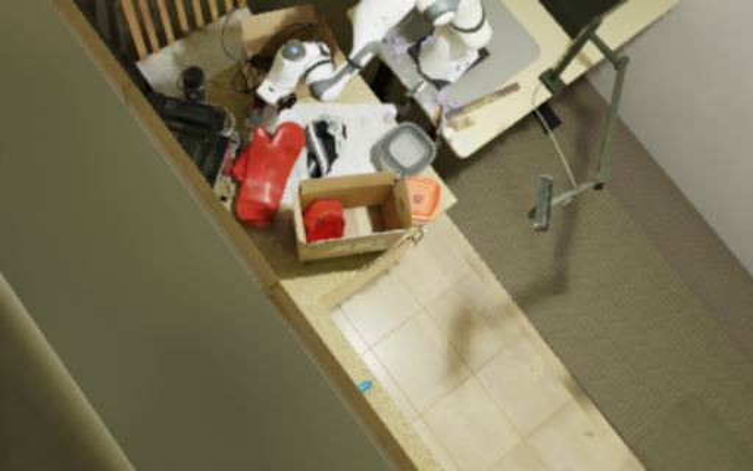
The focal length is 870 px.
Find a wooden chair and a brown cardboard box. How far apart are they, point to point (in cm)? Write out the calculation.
Wooden chair: at (130, 21), depth ≈ 299.3 cm
Brown cardboard box: at (366, 217), depth ≈ 294.2 cm
Difference in the image plane ≈ 106.3 cm
Depth difference = 299.3 - 294.2 = 5.1 cm
Distance = √(difference in the image plane² + depth difference²) = √(106.3² + 5.1²) = 106.4 cm
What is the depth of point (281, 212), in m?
2.910
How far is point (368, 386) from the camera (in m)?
2.760
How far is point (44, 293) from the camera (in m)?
1.244
